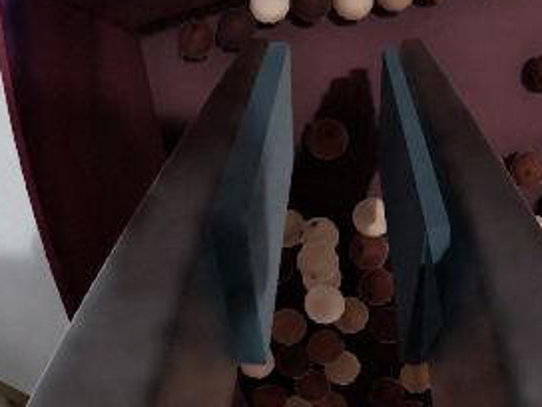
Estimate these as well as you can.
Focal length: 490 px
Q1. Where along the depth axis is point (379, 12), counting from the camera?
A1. 9.1 centimetres or so.

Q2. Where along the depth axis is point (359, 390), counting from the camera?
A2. 11.2 centimetres or so.

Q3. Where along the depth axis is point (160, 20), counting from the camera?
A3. 9.8 centimetres or so.

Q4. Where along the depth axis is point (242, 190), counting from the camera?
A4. 4.3 centimetres or so.

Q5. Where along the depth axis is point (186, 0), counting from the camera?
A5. 8.9 centimetres or so.

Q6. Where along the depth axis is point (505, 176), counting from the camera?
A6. 4.0 centimetres or so.

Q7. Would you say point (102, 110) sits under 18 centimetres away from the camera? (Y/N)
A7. Y

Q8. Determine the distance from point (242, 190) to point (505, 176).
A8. About 2.3 centimetres apart.

